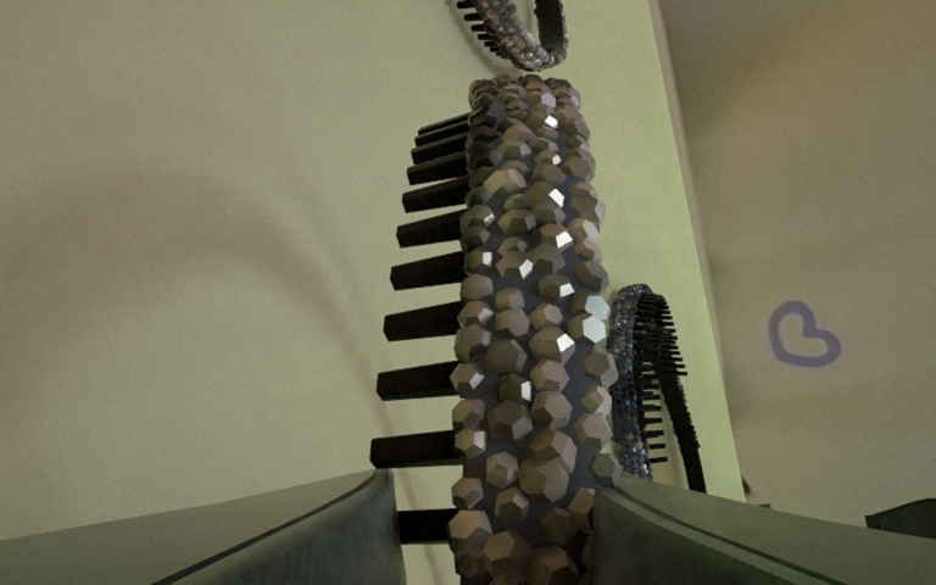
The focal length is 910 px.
1. Give me the fingertip distance to the blue glitter headband at pixel x=635, y=302. Measure in cm. Answer in a sentence.
I'd put it at 32.1 cm.
